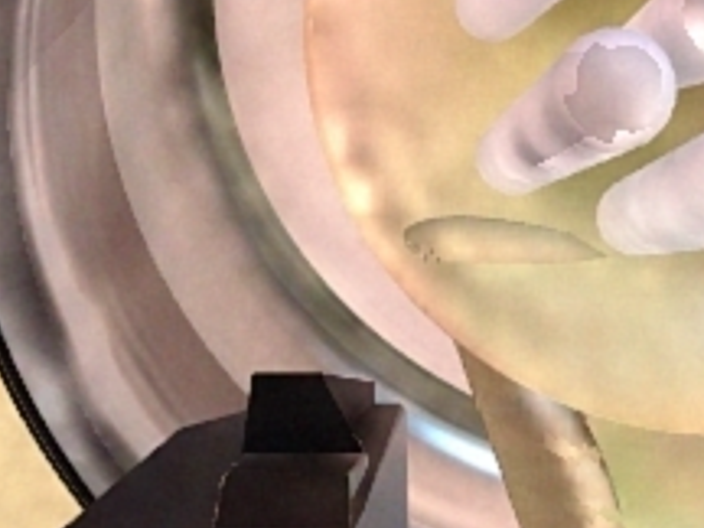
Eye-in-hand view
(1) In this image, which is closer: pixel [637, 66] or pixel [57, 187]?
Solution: pixel [637, 66]
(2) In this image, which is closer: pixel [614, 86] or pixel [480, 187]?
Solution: pixel [614, 86]
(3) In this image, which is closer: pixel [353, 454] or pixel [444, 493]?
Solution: pixel [353, 454]
